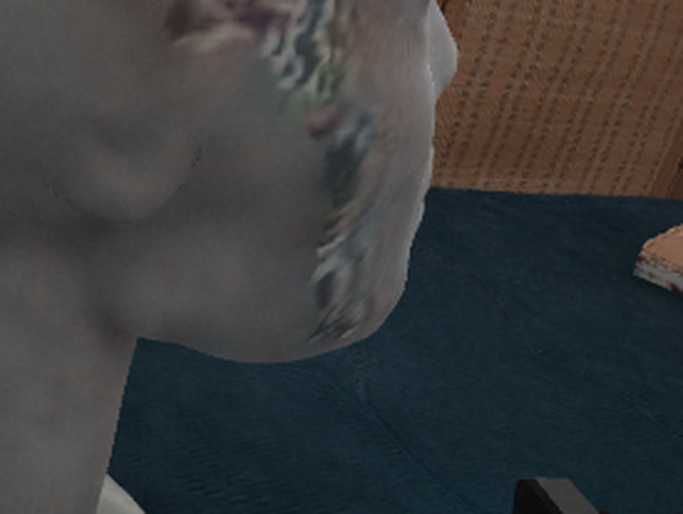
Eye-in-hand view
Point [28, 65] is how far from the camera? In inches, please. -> 5.7 in
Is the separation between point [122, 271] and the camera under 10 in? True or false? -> true
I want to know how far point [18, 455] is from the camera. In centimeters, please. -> 20.1 cm
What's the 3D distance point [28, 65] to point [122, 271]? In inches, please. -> 2.1 in
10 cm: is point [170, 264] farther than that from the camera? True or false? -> true
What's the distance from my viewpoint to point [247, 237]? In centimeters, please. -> 18.8 cm
